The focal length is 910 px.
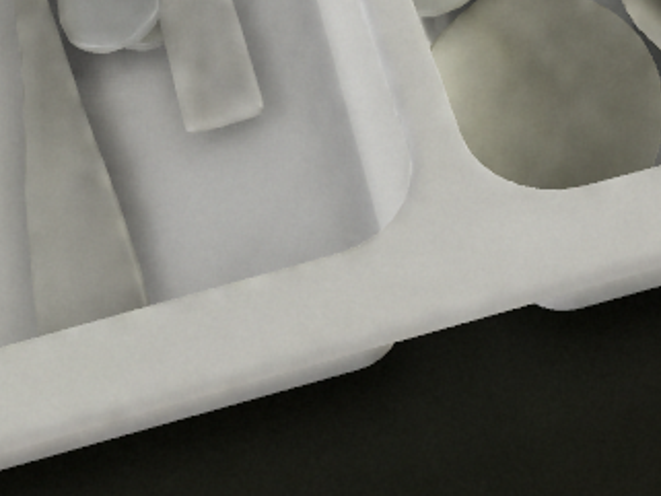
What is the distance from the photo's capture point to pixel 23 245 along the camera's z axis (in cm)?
14.9

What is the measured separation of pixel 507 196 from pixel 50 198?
84mm

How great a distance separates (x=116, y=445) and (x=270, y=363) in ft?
0.189

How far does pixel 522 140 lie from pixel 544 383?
3.7 cm

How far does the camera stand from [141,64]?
163mm

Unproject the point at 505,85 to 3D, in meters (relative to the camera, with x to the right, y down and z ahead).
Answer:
(0.029, -0.027, 0.146)

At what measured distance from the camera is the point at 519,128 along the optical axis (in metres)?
0.139

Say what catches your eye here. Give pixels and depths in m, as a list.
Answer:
- fork [64,190]: 0.146 m

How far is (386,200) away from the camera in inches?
4.75

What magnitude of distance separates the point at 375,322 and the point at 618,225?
2.5 cm

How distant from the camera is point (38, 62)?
0.159 m

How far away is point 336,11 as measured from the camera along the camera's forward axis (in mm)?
132

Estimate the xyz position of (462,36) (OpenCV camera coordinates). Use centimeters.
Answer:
(2.2, -3.6, 15.0)

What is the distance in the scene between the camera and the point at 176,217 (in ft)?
0.480

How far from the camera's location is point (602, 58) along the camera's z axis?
0.140 m
